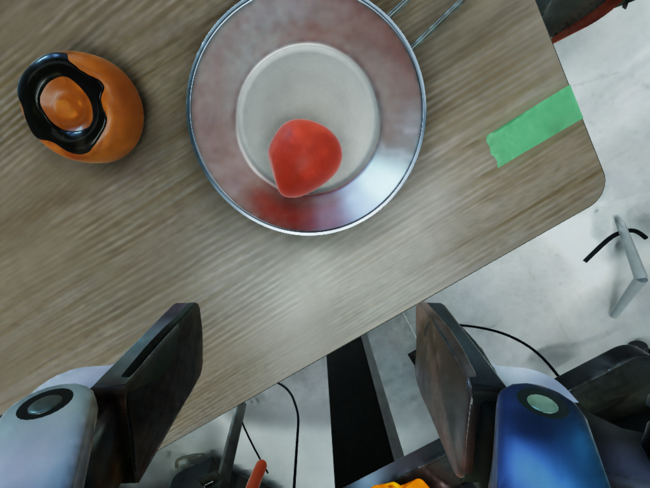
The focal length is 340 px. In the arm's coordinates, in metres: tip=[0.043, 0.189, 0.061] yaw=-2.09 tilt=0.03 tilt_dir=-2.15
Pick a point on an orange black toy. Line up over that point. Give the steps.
Orange black toy: pixel (86, 124)
Going straight down, the gripper lands at: (313, 229)
Error right in the picture ≈ -0.127 m
Error up in the picture ≈ 0.065 m
Picture right, in the arm's axes = (cos(yaw), sin(yaw)) = (cos(-2.09), sin(-2.09)) = (-0.496, -0.868)
Picture up, in the arm's axes = (-sin(yaw), cos(yaw)) = (0.868, -0.496)
Move = error right × picture right + error up × picture up = -0.127 × (-0.496, -0.868) + 0.065 × (0.868, -0.496) = (0.119, 0.078) m
Goal = tip + move = (0.043, 0.189) + (0.119, 0.078) = (0.162, 0.267) m
Length of the move = √(0.119² + 0.078²) = 0.142 m
Lined up to begin with (within 0.02 m)? 0.142 ≥ 0.02, so no
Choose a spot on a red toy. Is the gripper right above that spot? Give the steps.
Red toy: pixel (301, 149)
Going straight down, the gripper lands at: (313, 229)
Error right in the picture ≈ -0.005 m
Error up in the picture ≈ 0.053 m
Picture right, in the arm's axes = (cos(yaw), sin(yaw)) = (cos(-2.09), sin(-2.09)) = (-0.496, -0.868)
Picture up, in the arm's axes = (-sin(yaw), cos(yaw)) = (0.868, -0.496)
Move = error right × picture right + error up × picture up = -0.005 × (-0.496, -0.868) + 0.053 × (0.868, -0.496) = (0.048, -0.022) m
Goal = tip + move = (0.043, 0.189) + (0.048, -0.022) = (0.091, 0.167) m
Length of the move = √(0.048² + (-0.022)²) = 0.053 m
Lined up (within 0.02 m)? 0.053 ≥ 0.02, so no
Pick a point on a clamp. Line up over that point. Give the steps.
Clamp: pixel (222, 476)
Going straight down, the gripper lands at: (313, 229)
Error right in the picture ≈ -0.100 m
Error up in the picture ≈ -0.288 m
Picture right, in the arm's axes = (cos(yaw), sin(yaw)) = (cos(-2.09), sin(-2.09)) = (-0.496, -0.868)
Picture up, in the arm's axes = (-sin(yaw), cos(yaw)) = (0.868, -0.496)
Move = error right × picture right + error up × picture up = -0.100 × (-0.496, -0.868) + (-0.288) × (0.868, -0.496) = (-0.200, 0.230) m
Goal = tip + move = (0.043, 0.189) + (-0.200, 0.230) = (-0.157, 0.419) m
Length of the move = √((-0.200)² + 0.230²) = 0.305 m
Lined up to begin with (within 0.02 m)? 0.305 ≥ 0.02, so no
